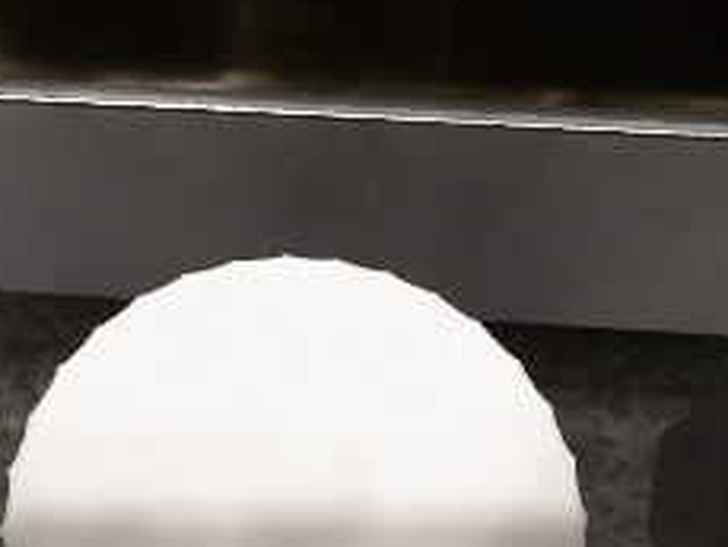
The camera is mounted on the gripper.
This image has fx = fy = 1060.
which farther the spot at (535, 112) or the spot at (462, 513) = The spot at (535, 112)
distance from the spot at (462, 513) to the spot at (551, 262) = 3.9 inches
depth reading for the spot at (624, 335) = 9.2 inches
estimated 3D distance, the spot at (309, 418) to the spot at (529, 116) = 3.0 inches
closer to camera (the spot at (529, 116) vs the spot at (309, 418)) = The spot at (309, 418)
